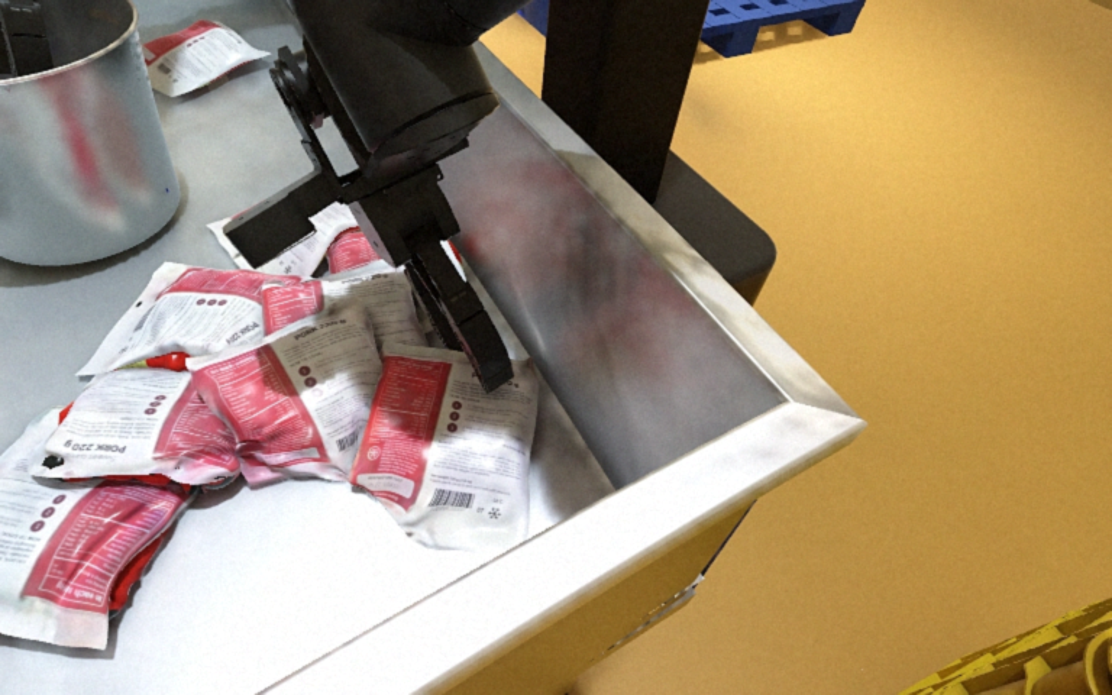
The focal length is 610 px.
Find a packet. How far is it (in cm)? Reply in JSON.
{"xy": [436, 409], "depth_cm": 50.1}
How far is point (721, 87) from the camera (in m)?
2.09
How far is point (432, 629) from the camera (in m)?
0.21
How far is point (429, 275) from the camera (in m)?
0.45
